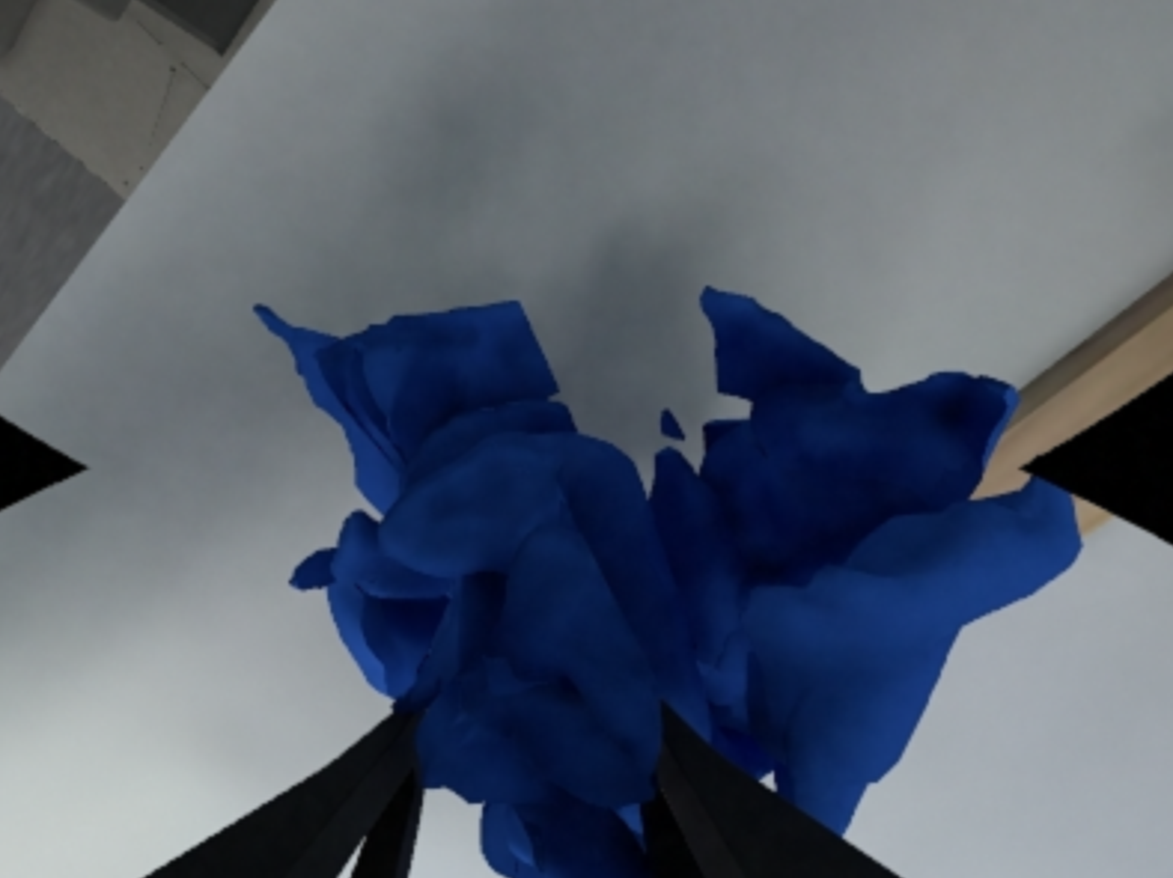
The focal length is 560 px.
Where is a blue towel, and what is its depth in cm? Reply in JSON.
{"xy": [590, 578], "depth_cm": 9.4}
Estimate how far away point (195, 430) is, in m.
0.247
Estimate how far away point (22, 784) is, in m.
0.324
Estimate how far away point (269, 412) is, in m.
0.246
